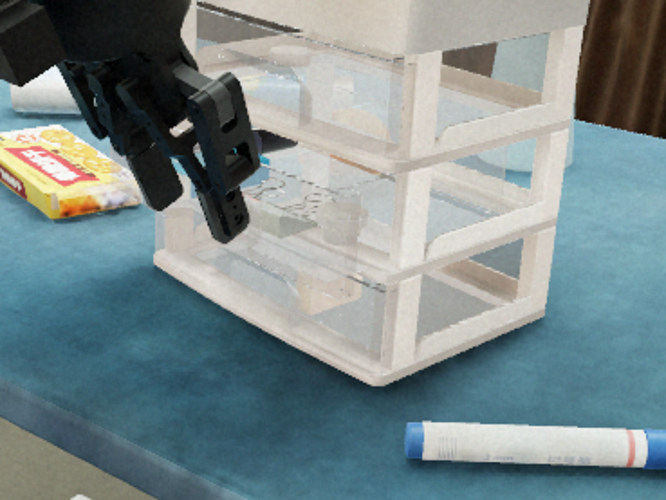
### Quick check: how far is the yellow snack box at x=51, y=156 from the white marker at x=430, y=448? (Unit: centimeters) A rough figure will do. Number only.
46

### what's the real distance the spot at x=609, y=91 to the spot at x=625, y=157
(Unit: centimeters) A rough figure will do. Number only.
46

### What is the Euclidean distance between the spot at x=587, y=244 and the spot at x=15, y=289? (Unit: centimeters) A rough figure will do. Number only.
40

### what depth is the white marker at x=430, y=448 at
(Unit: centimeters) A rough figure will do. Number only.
55

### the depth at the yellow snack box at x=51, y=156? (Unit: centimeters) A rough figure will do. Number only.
89

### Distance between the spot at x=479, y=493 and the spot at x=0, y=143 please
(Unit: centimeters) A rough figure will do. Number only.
54

